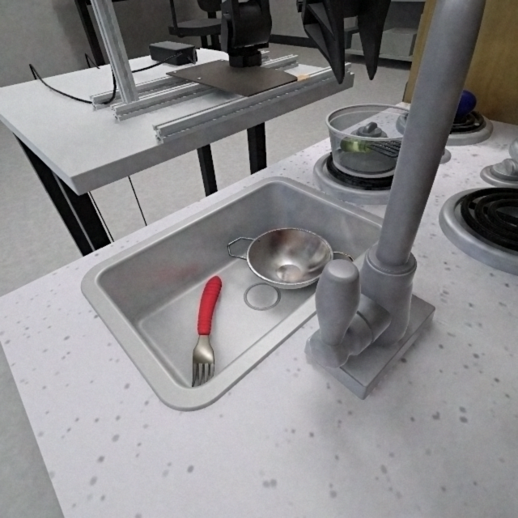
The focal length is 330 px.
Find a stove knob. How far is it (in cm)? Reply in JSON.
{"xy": [503, 169], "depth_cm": 38.3}
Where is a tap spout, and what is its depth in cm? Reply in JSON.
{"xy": [452, 52], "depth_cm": 12.3}
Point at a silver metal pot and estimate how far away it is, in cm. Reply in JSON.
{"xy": [281, 263], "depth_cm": 39.8}
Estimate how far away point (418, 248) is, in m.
0.309
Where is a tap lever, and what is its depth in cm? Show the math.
Pixel: (333, 282)
Opposite edges: (315, 302), (359, 302)
Size in the image = 359 - 315 = 44 px
Real size ≈ 2.1 cm
Depth = focal length × real size / size in the image = 330 × 2.1 / 44 = 15.8 cm
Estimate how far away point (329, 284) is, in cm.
14.9
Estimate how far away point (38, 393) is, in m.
0.223
